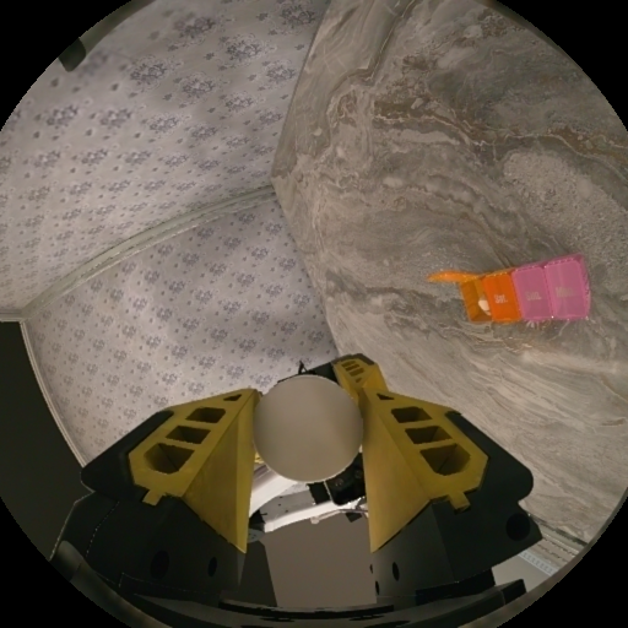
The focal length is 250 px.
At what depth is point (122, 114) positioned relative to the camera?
0.196m

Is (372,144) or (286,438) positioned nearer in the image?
(286,438)

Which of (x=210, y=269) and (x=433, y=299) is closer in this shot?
(x=433, y=299)

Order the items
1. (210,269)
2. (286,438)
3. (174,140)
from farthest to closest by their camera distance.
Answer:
(210,269), (174,140), (286,438)

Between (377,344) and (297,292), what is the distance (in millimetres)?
343

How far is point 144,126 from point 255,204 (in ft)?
1.461

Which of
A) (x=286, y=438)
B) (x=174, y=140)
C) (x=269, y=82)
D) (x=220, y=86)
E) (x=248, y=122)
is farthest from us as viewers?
(x=248, y=122)

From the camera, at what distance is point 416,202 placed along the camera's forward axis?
8.92 inches

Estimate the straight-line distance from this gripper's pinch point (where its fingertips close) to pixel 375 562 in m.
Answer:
0.068

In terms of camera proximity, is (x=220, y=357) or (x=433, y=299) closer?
(x=433, y=299)

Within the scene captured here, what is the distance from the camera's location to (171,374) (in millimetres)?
626

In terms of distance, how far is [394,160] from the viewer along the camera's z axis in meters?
0.222

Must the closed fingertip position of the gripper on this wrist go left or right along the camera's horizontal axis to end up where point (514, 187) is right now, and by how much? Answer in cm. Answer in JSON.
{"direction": "right", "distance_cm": 14.7}

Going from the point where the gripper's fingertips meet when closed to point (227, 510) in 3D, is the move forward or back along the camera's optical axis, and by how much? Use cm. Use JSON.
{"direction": "back", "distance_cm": 4.5}

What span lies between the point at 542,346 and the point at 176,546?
0.246 m

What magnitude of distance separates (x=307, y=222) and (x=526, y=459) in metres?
0.565

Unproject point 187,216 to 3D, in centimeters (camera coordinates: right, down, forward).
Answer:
(-35.8, -27.5, 60.8)

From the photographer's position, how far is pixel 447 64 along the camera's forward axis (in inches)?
4.13

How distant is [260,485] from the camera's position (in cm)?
29.2

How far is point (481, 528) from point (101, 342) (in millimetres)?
860

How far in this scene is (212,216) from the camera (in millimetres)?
629

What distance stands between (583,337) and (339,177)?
13.97 inches

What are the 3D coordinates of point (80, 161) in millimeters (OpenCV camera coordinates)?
(-373, -244, 218)

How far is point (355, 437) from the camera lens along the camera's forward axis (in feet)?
0.267

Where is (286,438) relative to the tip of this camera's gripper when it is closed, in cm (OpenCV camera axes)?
(-0.8, 1.0, -1.4)

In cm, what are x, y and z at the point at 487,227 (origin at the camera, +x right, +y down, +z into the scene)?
(14.3, -7.1, 16.3)

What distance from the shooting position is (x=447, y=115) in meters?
0.139
